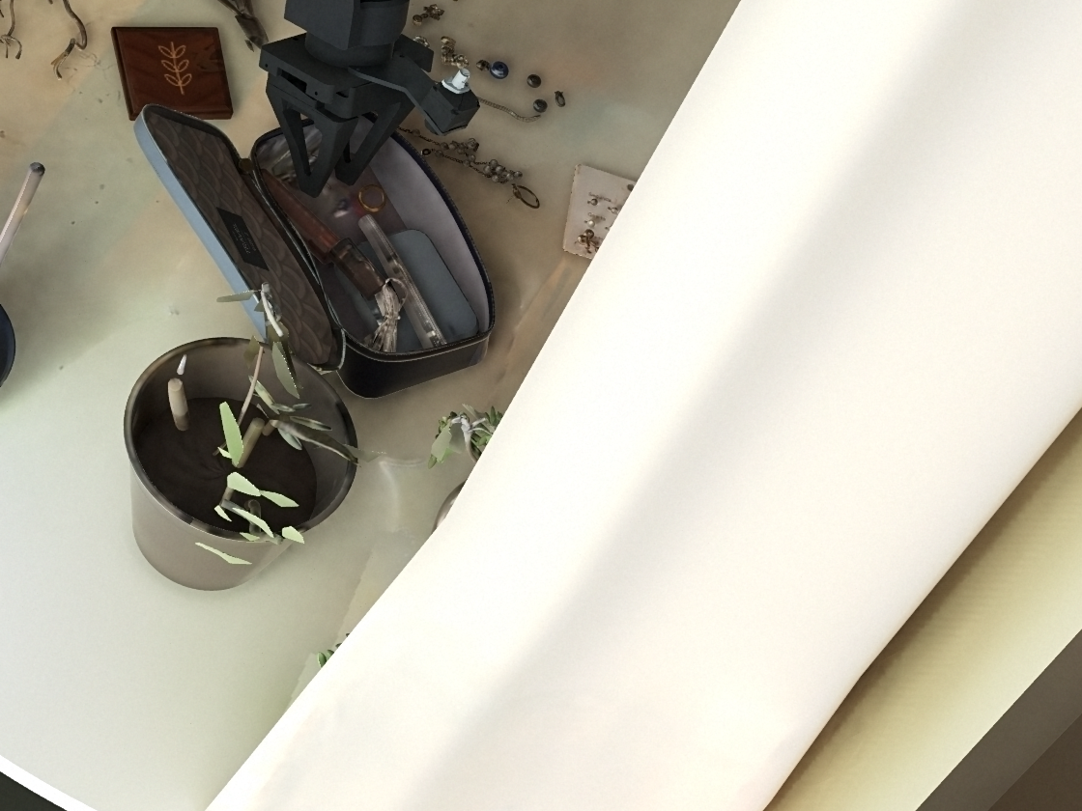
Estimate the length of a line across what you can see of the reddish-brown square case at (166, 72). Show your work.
Actual span ~ 7.4 cm
Opposite edges: (119, 73), (225, 72)
Apparent span = sqrt((225 - 119)**2 + (73 - 72)**2) = 106 px
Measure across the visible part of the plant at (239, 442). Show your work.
Actual span ~ 14.6 cm
Opposite edges: (132, 518), (328, 381)
Apparent span = sqrt((328 - 132)**2 + (518 - 381)**2) = 239 px
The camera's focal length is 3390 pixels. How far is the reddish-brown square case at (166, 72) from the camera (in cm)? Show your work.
Depth = focal length * actual span / apparent span = 3390 * 7.4 / 106 = 236.7 cm
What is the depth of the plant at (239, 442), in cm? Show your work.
Depth = focal length * actual span / apparent span = 3390 * 14.6 / 239 = 207.1 cm
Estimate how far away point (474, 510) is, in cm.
165.0
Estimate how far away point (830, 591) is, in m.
1.666
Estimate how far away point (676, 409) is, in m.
1.533
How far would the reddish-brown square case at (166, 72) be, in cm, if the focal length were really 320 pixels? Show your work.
Depth = focal length * actual span / apparent span = 320 * 7.4 / 106 = 22.3 cm
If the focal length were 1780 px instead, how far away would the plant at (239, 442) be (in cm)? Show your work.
Depth = focal length * actual span / apparent span = 1780 * 14.6 / 239 = 108.7 cm
